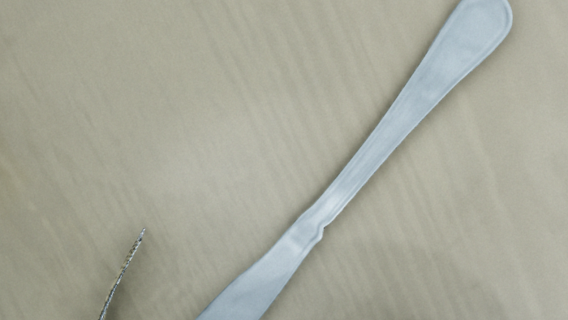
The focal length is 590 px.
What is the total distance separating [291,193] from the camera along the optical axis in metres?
0.220

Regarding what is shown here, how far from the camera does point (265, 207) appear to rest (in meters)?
0.221

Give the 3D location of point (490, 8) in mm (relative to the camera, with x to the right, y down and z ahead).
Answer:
(73, -53, 205)

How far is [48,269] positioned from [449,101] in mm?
163

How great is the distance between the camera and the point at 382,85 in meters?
0.214

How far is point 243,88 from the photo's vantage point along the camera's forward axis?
0.219 metres

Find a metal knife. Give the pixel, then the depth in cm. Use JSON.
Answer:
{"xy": [415, 101], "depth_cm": 21.0}

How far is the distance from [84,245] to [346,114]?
0.362ft

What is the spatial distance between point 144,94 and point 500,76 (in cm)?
13.0

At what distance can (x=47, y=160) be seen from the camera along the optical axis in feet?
0.744

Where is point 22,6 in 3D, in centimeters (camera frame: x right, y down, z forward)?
(-9.6, -5.6, 22.3)

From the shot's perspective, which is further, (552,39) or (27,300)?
(27,300)

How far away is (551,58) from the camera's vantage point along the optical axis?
0.208 meters

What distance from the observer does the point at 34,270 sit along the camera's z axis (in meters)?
0.230

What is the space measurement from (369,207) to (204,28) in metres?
0.089

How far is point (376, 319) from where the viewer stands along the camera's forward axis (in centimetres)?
22.0
